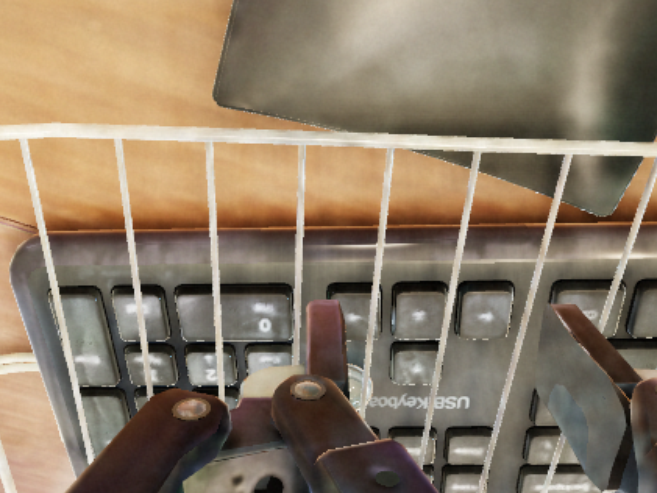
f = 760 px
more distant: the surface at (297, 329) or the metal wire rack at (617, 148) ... surface at (297, 329)
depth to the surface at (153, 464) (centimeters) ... 10
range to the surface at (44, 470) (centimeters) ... 30
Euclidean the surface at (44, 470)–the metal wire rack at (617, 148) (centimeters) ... 25
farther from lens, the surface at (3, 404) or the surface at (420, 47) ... surface at (3, 404)
